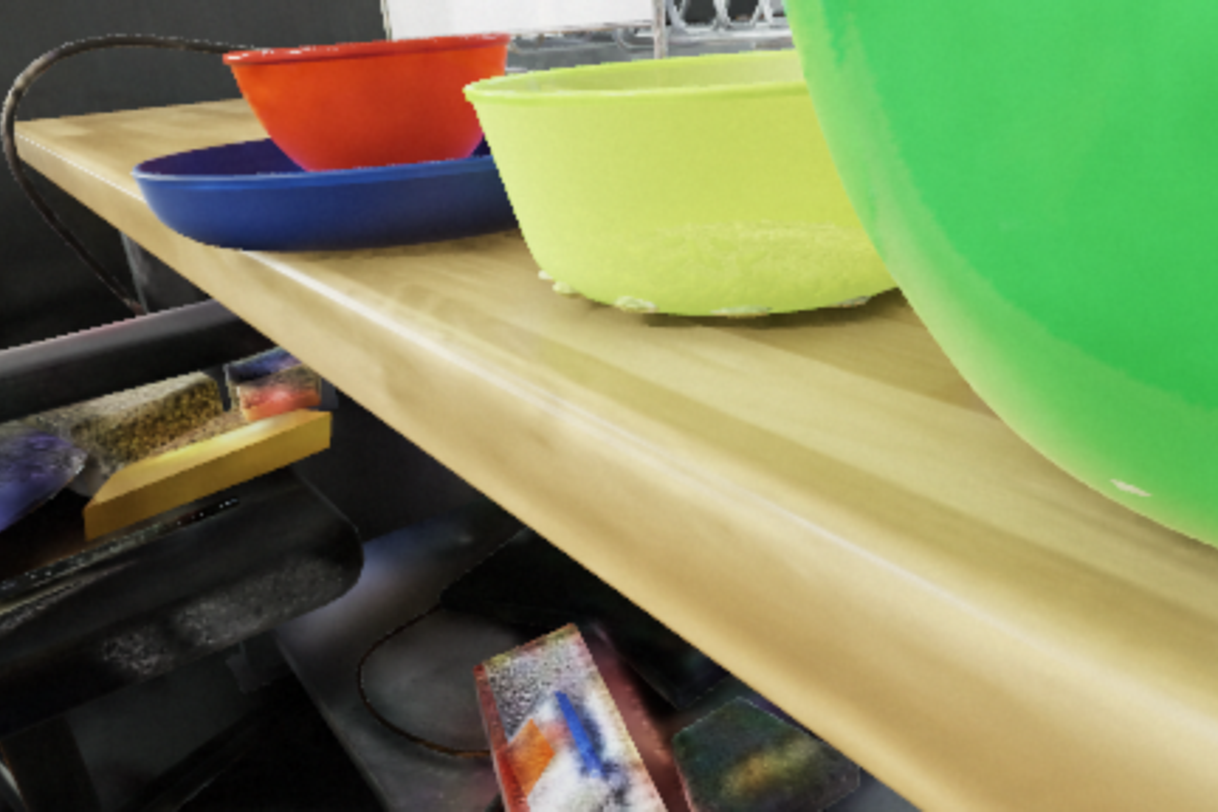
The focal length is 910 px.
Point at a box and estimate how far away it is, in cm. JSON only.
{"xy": [568, 765], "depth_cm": 81.3}
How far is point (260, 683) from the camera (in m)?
1.262
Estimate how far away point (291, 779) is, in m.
1.099
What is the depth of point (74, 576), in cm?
68.5
